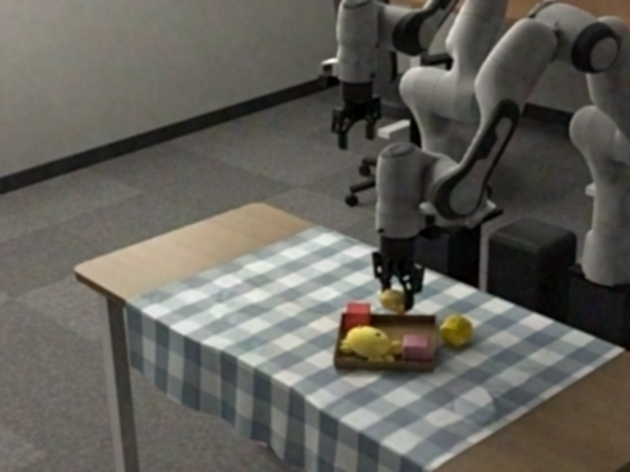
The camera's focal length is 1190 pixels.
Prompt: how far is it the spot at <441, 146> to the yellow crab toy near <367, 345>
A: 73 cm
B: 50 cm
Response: A: 73 cm

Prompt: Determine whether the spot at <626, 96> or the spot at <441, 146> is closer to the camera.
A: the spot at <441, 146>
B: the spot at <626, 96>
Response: B: the spot at <626, 96>

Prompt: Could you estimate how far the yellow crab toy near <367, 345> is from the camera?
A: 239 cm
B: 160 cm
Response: A: 239 cm

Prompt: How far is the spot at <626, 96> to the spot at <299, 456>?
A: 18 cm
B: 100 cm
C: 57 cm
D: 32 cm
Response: B: 100 cm

